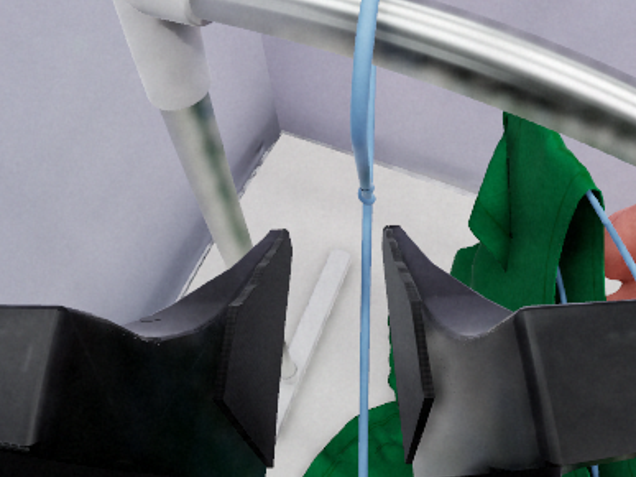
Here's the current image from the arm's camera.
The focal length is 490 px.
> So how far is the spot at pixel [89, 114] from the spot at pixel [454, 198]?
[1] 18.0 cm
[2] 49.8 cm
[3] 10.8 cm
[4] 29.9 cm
[2]
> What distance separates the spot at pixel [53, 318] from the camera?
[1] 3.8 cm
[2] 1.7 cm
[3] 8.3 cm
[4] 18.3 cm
[1]
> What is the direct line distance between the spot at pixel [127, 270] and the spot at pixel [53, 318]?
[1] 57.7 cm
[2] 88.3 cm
[1]
